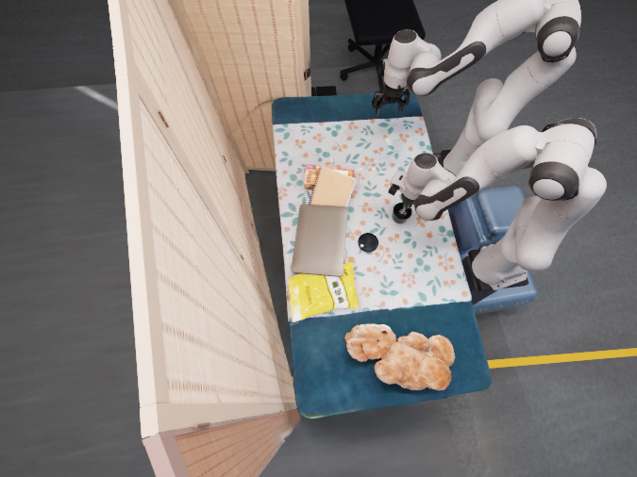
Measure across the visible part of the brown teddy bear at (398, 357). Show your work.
True size ≈ 34.4 cm
Edges: (347, 348), (449, 366)
Apparent size = √((449 - 347)² + (366 - 348)²) = 104 px
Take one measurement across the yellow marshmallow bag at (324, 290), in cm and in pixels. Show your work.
True size ≈ 25.2 cm
Edges: (289, 299), (354, 284)
Apparent size = √((354 - 289)² + (299 - 284)²) = 67 px
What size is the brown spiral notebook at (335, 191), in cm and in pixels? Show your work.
True size ≈ 15.6 cm
Edges: (314, 184), (350, 196)
Apparent size = √((350 - 314)² + (196 - 184)²) = 38 px
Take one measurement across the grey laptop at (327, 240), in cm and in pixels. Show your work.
True size ≈ 19.8 cm
Edges: (295, 237), (345, 242)
Apparent size = √((345 - 295)² + (242 - 237)²) = 50 px
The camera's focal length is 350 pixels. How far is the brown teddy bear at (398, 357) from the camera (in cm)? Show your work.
Distance = focal length · true size / apparent size = 350 · 34.4 / 104 = 115.8 cm
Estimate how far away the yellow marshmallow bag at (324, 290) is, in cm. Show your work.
Distance = focal length · true size / apparent size = 350 · 25.2 / 67 = 131.6 cm
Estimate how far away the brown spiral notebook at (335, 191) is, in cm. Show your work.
Distance = focal length · true size / apparent size = 350 · 15.6 / 38 = 143.7 cm
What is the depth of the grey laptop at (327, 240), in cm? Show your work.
Distance = focal length · true size / apparent size = 350 · 19.8 / 50 = 138.6 cm
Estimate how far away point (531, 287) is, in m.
1.93
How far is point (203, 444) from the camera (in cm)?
42.7
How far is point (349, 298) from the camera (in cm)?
135.0
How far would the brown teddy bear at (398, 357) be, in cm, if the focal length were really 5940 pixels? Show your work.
Distance = focal length · true size / apparent size = 5940 · 34.4 / 104 = 1964.8 cm
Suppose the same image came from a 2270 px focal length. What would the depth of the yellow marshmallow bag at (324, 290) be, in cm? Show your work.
Distance = focal length · true size / apparent size = 2270 · 25.2 / 67 = 853.8 cm
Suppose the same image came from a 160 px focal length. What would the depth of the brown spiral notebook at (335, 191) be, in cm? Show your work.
Distance = focal length · true size / apparent size = 160 · 15.6 / 38 = 65.7 cm
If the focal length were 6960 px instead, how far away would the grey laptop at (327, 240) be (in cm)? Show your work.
Distance = focal length · true size / apparent size = 6960 · 19.8 / 50 = 2756.2 cm
